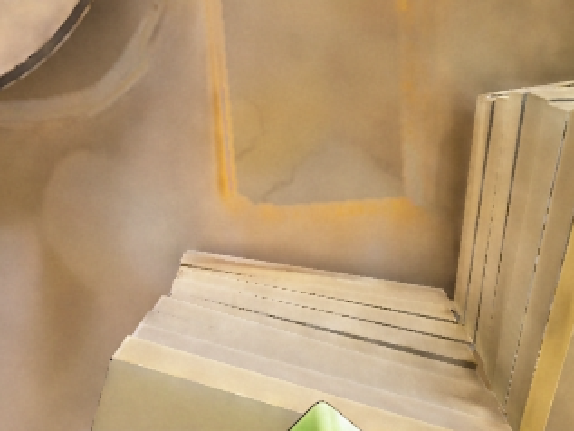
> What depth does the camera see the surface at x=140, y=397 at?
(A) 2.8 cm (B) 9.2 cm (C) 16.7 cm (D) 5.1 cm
C
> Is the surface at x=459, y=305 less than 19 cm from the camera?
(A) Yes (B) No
B
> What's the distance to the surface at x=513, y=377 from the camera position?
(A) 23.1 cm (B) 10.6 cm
A
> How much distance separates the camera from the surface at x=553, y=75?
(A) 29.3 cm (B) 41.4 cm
A
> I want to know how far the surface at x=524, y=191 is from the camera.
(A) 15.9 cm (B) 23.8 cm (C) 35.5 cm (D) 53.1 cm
B
